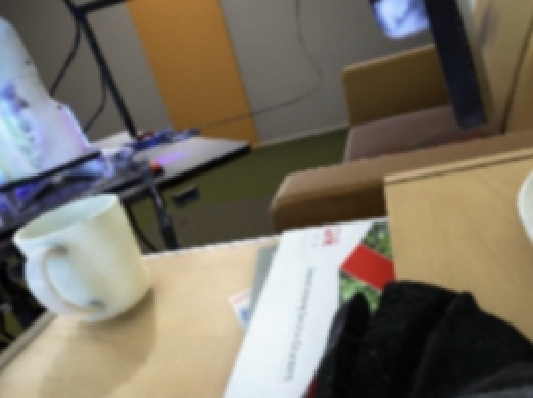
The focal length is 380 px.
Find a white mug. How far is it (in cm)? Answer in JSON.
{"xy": [103, 270], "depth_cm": 33.0}
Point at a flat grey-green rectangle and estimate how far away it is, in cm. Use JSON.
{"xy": [266, 252], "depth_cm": 38.3}
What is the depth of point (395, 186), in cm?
36.3
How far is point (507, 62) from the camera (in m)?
1.166
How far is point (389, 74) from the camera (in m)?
1.839
